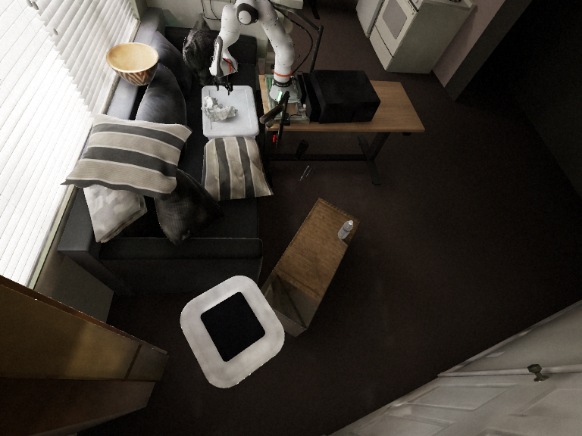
The white rounded box at (214, 332) sits 1.24 m from the camera.
The large black box at (339, 100) sits 1.97 m from the camera.
The white checkered cloth at (224, 112) sits 2.11 m from the camera.
The striped pillow at (119, 154) sits 1.34 m from the camera.
The zebra patterned wooden bowl at (133, 63) sits 1.95 m from the camera.
The dark couch pillow at (182, 217) sits 1.49 m from the camera.
Point (257, 339) lies at roughly 1.25 m from the camera.
In terms of distance to the camera, between point (290, 250) and point (135, 244) the larger belongs to point (290, 250).
